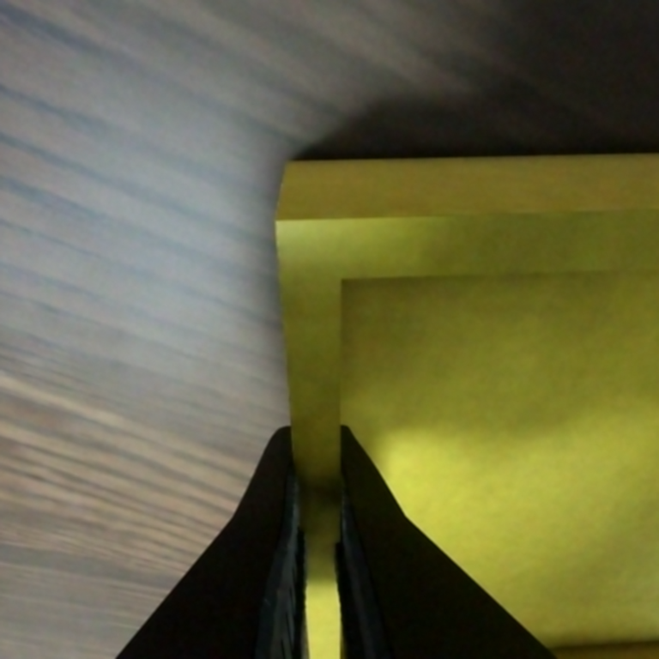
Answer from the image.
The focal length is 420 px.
Which is more close to camera, pixel (172, 470) or pixel (529, 578)?

pixel (172, 470)

how far away is pixel (317, 344) from pixel (169, 14)
Measure in mm. Just the number.

63

What's the camera depth reading for pixel (168, 114) (mm)? Just the number.

80

